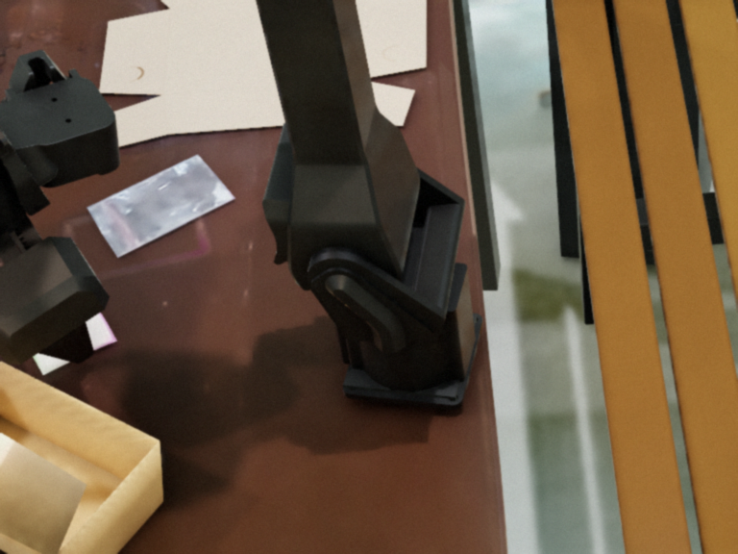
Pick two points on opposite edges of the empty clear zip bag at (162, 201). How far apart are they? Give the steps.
Real size ≈ 7.7 cm
Edge pixels: (101, 232), (216, 175)
Size in the image = √((216 - 101)² + (232 - 175)²) = 128 px
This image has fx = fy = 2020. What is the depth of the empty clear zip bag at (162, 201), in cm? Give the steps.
Distance = focal length × real size / size in the image = 2020 × 7.7 / 128 = 121.5 cm
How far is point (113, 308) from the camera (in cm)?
114.3
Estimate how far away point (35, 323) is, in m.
1.007
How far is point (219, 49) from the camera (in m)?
1.283
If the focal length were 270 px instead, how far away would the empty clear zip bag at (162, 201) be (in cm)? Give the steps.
Distance = focal length × real size / size in the image = 270 × 7.7 / 128 = 16.2 cm
